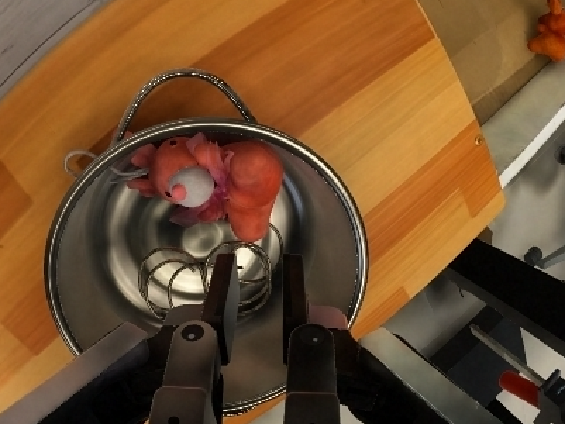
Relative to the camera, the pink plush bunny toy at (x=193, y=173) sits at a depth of fourteen centimetres.
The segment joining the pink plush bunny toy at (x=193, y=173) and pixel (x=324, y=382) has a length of nine centimetres.
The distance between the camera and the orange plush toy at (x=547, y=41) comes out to twenty-eight centimetres.
